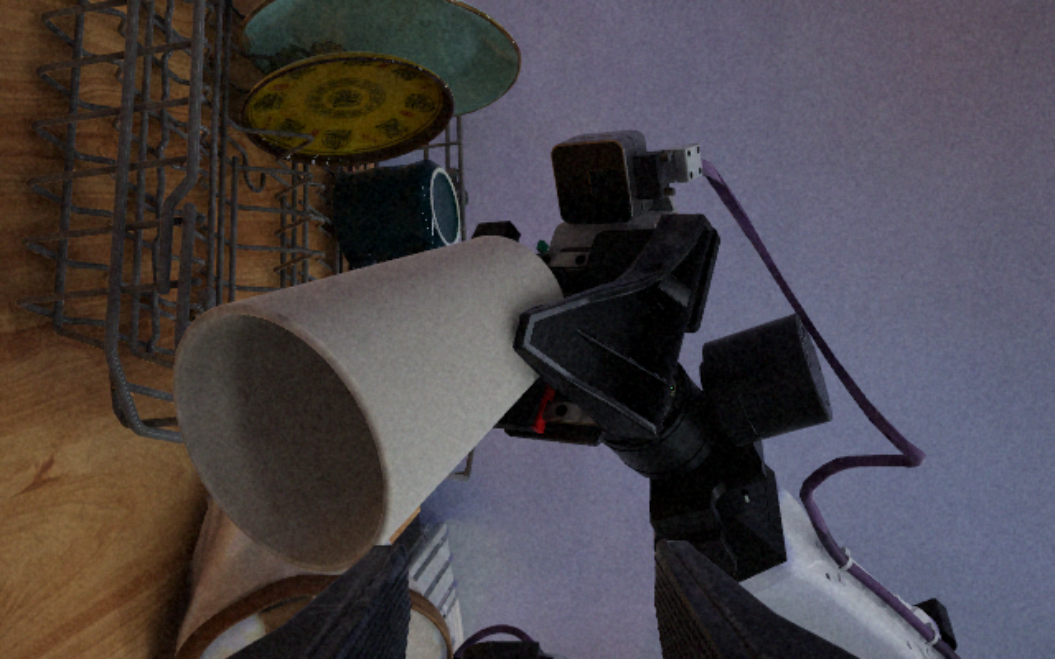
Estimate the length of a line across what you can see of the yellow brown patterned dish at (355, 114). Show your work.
Real size ≈ 15.1 cm
Edge pixels: (240, 108), (454, 108)
Size in pixels = 454 - 240 = 214 px
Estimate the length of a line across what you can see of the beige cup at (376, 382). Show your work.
Real size ≈ 7.8 cm
Edge pixels: (347, 272), (411, 513)
Size in pixels = √((411 - 347)² + (513 - 272)²) = 249 px
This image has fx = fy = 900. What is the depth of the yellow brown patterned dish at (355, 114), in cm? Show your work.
Depth = focal length × real size / size in pixels = 900 × 15.1 / 214 = 63.5 cm
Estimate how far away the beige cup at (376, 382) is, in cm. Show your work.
Depth = focal length × real size / size in pixels = 900 × 7.8 / 249 = 28.2 cm
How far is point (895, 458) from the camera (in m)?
0.447
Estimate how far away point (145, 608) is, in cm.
49.0
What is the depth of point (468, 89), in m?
0.712
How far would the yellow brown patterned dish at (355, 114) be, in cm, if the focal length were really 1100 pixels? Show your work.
Depth = focal length × real size / size in pixels = 1100 × 15.1 / 214 = 77.6 cm
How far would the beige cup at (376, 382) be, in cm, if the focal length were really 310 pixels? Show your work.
Depth = focal length × real size / size in pixels = 310 × 7.8 / 249 = 9.7 cm
